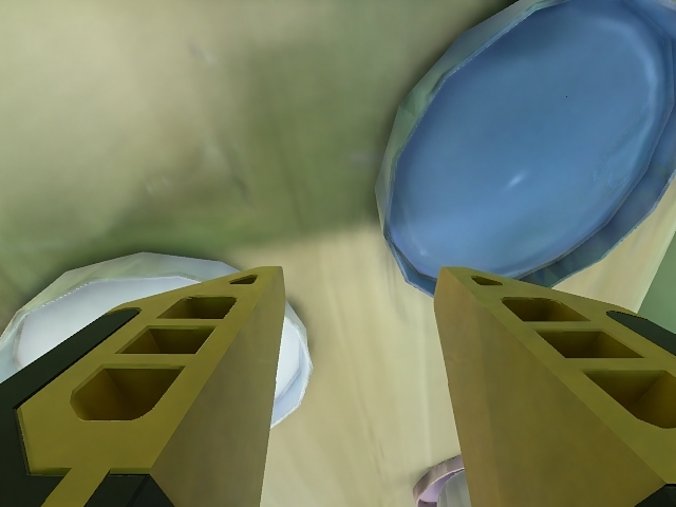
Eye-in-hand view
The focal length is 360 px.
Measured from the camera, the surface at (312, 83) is 12.8 cm away.
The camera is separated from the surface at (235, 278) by 7.9 cm.
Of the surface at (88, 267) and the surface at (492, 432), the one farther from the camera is the surface at (88, 267).
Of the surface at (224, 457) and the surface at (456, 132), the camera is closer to the surface at (224, 457).
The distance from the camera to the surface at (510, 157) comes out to 15.8 cm.
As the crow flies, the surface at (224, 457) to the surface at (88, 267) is 13.2 cm.
